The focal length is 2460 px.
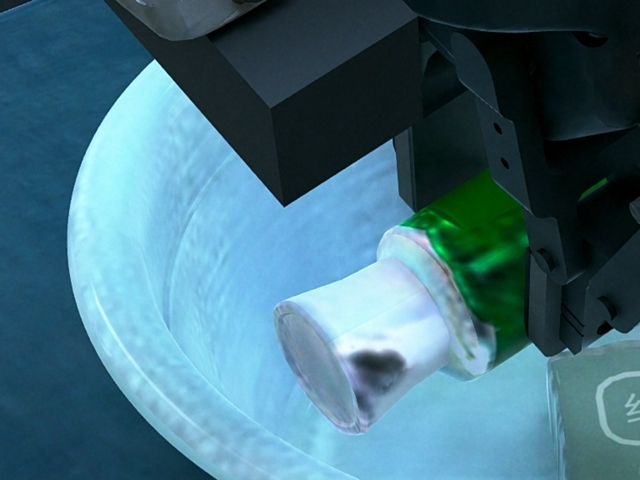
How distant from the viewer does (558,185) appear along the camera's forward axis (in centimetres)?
44.9

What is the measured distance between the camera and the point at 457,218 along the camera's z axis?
50.5 centimetres

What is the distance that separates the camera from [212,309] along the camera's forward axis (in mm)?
584

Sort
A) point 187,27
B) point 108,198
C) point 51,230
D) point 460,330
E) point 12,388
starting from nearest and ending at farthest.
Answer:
point 187,27, point 460,330, point 108,198, point 12,388, point 51,230

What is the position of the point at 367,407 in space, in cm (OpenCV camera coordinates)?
(0.9, 3.4, 49.4)

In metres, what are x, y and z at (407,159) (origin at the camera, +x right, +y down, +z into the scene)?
(0.018, -0.017, 0.510)

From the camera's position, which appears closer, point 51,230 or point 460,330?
point 460,330

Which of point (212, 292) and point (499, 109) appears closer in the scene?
point (499, 109)

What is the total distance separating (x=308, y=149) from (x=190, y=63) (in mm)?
23

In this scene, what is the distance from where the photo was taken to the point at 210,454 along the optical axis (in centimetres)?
46.9

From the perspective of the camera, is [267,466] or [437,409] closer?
[267,466]

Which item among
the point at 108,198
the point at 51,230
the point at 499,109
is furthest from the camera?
the point at 51,230

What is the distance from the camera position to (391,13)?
341 mm

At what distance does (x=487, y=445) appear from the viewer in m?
0.600

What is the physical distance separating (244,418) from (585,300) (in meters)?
0.070

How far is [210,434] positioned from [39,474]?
147mm

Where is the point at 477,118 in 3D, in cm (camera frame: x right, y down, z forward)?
(3.3, -2.5, 51.1)

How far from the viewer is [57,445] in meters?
0.618

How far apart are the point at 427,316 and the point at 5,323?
192 millimetres

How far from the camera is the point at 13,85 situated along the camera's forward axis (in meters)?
0.758

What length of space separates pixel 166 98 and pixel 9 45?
216mm

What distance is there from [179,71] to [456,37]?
0.078 metres

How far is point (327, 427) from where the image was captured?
0.612m
